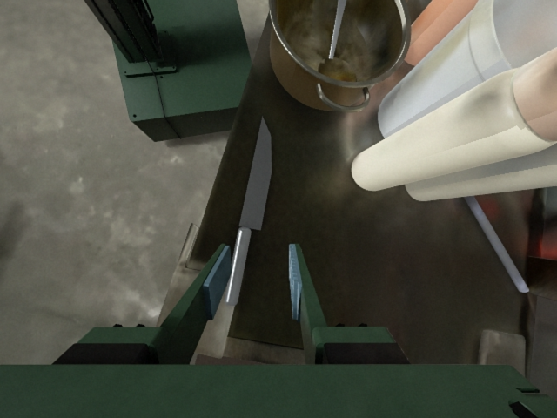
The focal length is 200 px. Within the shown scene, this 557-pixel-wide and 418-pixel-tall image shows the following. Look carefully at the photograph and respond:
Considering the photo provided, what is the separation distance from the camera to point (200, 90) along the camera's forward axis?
2.602ft

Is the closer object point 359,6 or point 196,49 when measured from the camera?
point 359,6

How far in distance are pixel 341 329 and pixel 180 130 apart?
1013mm

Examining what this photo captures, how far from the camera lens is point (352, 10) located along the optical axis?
0.331 metres

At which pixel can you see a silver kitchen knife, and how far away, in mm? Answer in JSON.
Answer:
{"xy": [261, 159], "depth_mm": 318}

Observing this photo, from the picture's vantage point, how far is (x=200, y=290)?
3.83 inches

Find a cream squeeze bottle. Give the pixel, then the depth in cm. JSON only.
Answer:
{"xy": [483, 121], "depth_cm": 16.2}

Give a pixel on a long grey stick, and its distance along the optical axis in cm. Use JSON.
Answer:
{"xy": [478, 212], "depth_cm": 37.3}

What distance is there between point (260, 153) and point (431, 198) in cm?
29.4

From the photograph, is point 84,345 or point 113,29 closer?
point 84,345

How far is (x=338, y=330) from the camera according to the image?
66 mm

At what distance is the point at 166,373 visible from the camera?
51 mm

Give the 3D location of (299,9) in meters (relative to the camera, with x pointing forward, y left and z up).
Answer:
(0.319, -0.035, 0.323)

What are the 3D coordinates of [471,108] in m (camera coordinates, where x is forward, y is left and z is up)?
(0.170, -0.166, 0.087)

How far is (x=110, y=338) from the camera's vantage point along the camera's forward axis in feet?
0.207

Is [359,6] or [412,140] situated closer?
[412,140]

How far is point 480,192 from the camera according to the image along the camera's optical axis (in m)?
0.262

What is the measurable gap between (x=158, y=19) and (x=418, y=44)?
0.967m

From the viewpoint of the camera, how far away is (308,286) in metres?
0.098

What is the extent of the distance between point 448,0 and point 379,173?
278 mm
